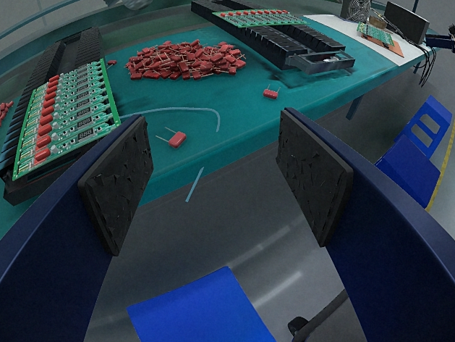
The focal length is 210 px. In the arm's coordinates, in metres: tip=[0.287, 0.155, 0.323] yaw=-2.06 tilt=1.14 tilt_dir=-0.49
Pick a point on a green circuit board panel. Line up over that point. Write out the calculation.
Green circuit board panel: at (278, 17)
Going straight down, the gripper lands at: (218, 270)
Error right in the picture ≈ 0.134 m
Error up in the picture ≈ 0.358 m
Picture right, in the arm's axes = (cos(yaw), sin(yaw)) = (cos(-2.06), sin(-2.06)) = (-0.470, -0.883)
Picture up, in the arm's axes = (-sin(yaw), cos(yaw)) = (0.883, -0.470)
Move = error right * picture right + error up * picture up = 0.134 * (-0.470, -0.883) + 0.358 * (0.883, -0.470) = (0.253, -0.287) m
Target = tip + move = (0.287, 0.155) + (0.253, -0.287) = (0.540, -0.132) m
Length of the move = sqrt(0.253^2 + (-0.287)^2) = 0.383 m
Lined up before the move (within 0.02 m)? 0.383 >= 0.02, so no
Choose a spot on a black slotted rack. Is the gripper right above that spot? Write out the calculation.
Black slotted rack: at (320, 59)
Going straight down, the gripper lands at: (218, 270)
Error right in the picture ≈ 0.167 m
Error up in the picture ≈ 0.219 m
Picture right, in the arm's axes = (cos(yaw), sin(yaw)) = (cos(-2.06), sin(-2.06)) = (-0.470, -0.883)
Picture up, in the arm's axes = (-sin(yaw), cos(yaw)) = (0.883, -0.470)
Move = error right * picture right + error up * picture up = 0.167 * (-0.470, -0.883) + 0.219 * (0.883, -0.470) = (0.115, -0.250) m
Target = tip + move = (0.287, 0.155) + (0.115, -0.250) = (0.402, -0.095) m
Length of the move = sqrt(0.115^2 + (-0.250)^2) = 0.275 m
Lined up (within 0.02 m)? 0.275 >= 0.02, so no
